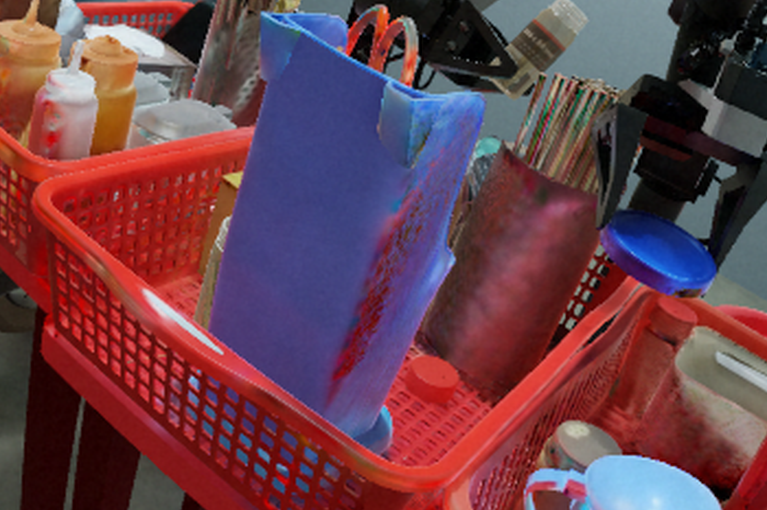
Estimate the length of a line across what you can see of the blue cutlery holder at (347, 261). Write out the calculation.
Real size ≈ 13.4 cm
Opposite edges: (232, 209), (453, 255)
Apparent size = √((453 − 232)² + (255 − 209)²) = 226 px
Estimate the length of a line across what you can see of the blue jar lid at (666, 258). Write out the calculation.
Real size ≈ 7.6 cm
Opposite edges: (607, 223), (709, 284)
Apparent size = √((709 − 607)² + (284 − 223)²) = 119 px
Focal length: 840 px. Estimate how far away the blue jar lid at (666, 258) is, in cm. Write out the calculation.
Distance from the camera = focal length × real size / apparent size = 840 × 7.6 / 119 = 53.6 cm
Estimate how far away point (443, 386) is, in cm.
64.8
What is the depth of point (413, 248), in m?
0.467
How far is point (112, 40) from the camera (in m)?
0.640
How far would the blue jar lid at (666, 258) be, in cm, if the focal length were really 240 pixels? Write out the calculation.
Distance from the camera = focal length × real size / apparent size = 240 × 7.6 / 119 = 15.3 cm
